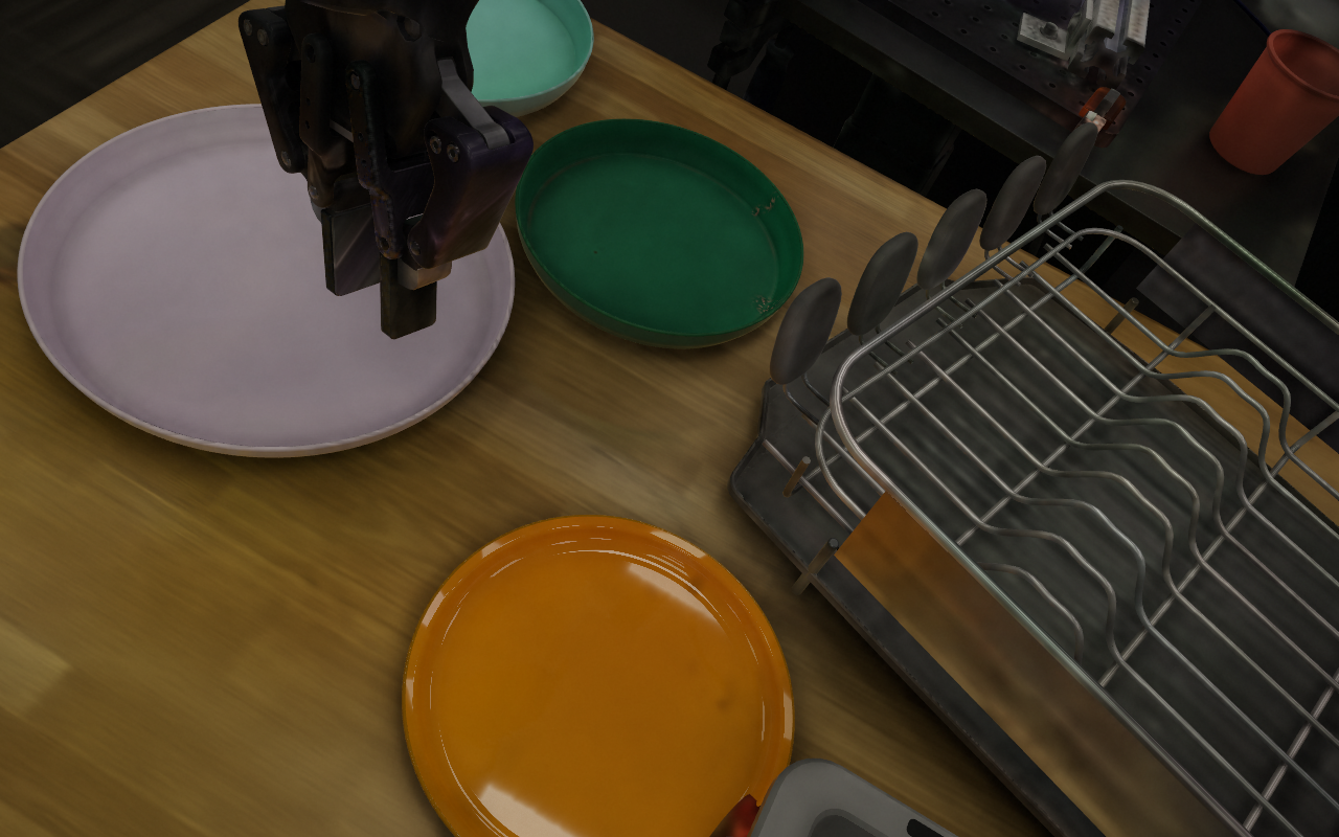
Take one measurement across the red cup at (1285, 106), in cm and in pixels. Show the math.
True span ≈ 6.6 cm
Edge pixels: (1242, 80), (1322, 129)
Apparent span = √((1322 - 1242)² + (129 - 80)²) = 94 px
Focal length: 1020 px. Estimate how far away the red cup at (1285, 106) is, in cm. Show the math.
Depth = focal length · true span / apparent span = 1020 · 6.6 / 94 = 71.6 cm
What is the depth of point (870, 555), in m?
0.457
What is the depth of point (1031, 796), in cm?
46.7
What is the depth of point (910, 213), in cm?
73.2
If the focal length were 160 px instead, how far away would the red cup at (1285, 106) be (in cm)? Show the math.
Depth = focal length · true span / apparent span = 160 · 6.6 / 94 = 11.2 cm
